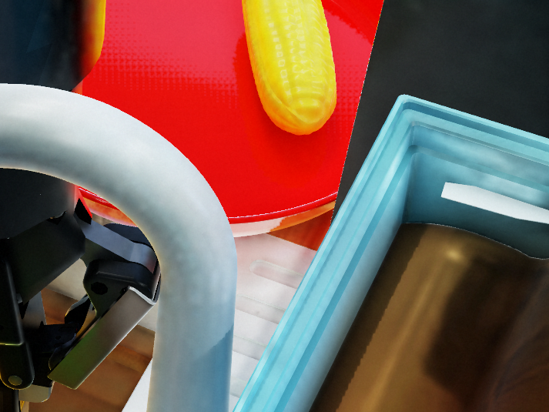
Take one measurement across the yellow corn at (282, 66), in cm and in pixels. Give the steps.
Physical size ≈ 3.2 cm
Edge pixels: (252, 71), (332, 58)
Size in the image = sqrt((332 - 252)^2 + (71 - 58)^2) = 81 px
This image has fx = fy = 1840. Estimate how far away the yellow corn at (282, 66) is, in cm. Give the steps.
Distance from the camera = focal length * physical size / size in the image = 1840 * 3.2 / 81 = 72.7 cm
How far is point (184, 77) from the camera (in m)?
0.742
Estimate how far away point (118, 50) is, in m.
0.752
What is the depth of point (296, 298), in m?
0.455
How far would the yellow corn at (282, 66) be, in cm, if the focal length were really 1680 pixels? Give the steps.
Distance from the camera = focal length * physical size / size in the image = 1680 * 3.2 / 81 = 66.4 cm
